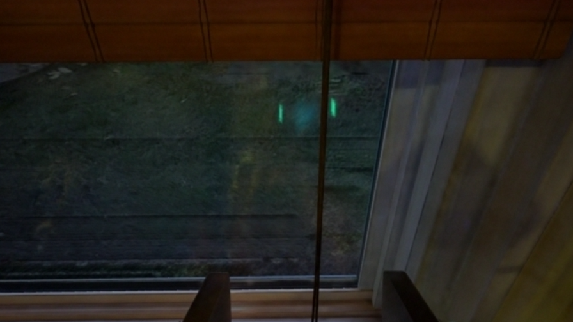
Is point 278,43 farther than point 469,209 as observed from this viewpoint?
No

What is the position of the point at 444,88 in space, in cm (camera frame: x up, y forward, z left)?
(4.7, 22.9, -10.3)

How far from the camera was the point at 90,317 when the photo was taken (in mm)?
381

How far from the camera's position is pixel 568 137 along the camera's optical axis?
167 mm

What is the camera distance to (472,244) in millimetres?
252

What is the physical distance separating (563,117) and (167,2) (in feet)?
0.627

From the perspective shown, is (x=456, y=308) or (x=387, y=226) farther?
(x=387, y=226)

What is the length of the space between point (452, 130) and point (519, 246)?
81 millimetres

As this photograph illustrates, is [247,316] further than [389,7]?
Yes

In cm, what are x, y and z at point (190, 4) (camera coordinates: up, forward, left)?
(6.7, 15.3, 4.1)

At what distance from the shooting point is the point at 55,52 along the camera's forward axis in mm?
166

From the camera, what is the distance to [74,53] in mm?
166

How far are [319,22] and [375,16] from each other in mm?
24

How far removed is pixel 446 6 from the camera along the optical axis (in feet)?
0.496

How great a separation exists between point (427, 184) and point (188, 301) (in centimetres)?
28.3

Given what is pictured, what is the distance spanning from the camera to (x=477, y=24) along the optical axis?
0.155 metres

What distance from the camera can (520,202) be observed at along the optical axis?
199 millimetres
